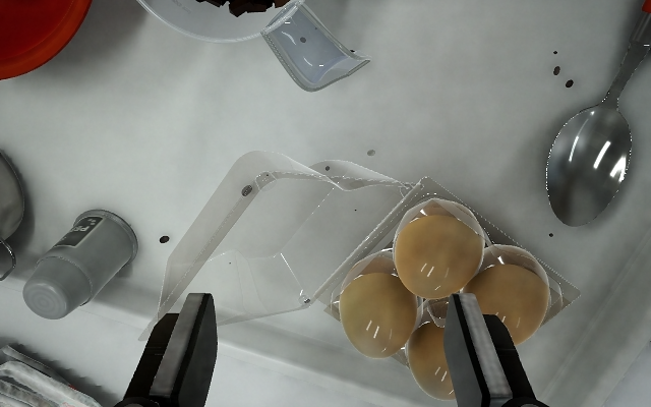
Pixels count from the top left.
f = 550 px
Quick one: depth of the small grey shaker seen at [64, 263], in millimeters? I'd say 320 mm.
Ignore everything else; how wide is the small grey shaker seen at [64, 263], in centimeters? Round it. Approximately 4 cm.
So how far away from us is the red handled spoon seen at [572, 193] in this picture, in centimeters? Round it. 29 cm or so.
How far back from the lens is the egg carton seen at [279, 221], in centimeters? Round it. It's roughly 28 cm from the lens.
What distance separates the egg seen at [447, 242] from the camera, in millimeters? Looks like 271 mm.
